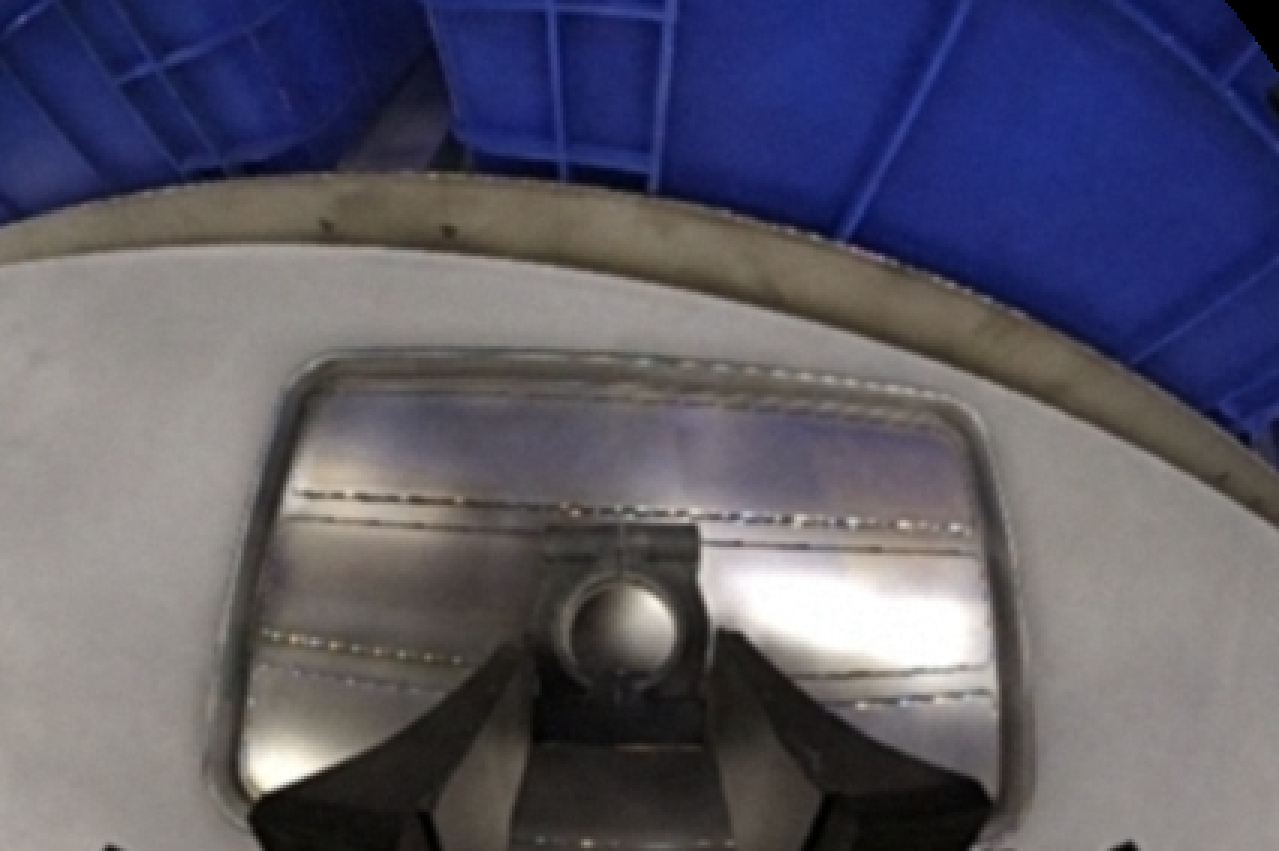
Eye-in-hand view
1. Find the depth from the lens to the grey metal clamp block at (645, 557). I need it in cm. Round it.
13
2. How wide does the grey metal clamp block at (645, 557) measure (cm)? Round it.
4
